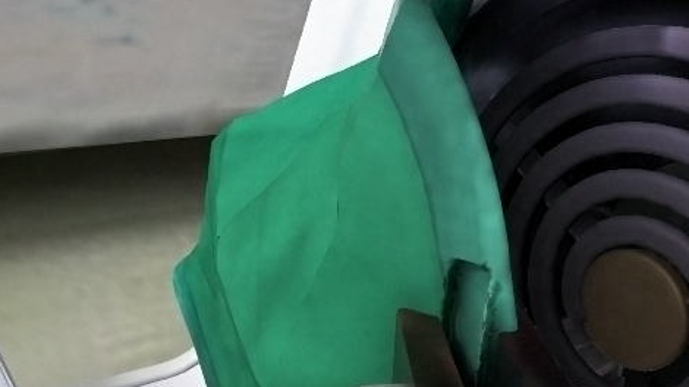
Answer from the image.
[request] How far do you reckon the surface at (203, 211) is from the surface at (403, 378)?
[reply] about 585 mm
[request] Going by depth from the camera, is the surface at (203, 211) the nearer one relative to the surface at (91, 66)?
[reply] no
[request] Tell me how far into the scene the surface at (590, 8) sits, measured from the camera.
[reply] about 246 mm
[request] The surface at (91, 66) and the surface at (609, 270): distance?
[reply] about 392 mm
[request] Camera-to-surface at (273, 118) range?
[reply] about 252 mm
